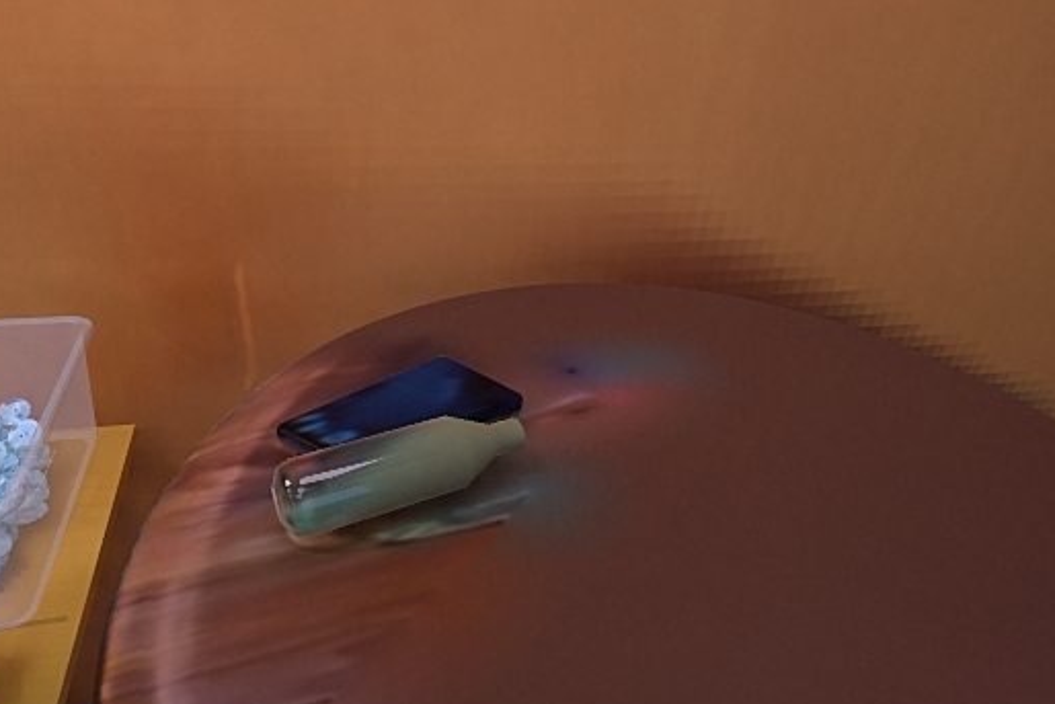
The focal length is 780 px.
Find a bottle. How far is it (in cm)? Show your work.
Location: (440, 464)
Edge pixels: (275, 505), (521, 426)
Apparent size = sqrt((521 - 275)**2 + (505 - 426)**2) = 258 px
Real size ~ 17.1 cm
Distance from the camera = focal length * real size / apparent size = 780 * 17.1 / 258 = 51.7 cm
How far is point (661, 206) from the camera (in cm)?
91.0
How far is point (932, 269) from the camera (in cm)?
105.2
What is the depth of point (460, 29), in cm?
75.8
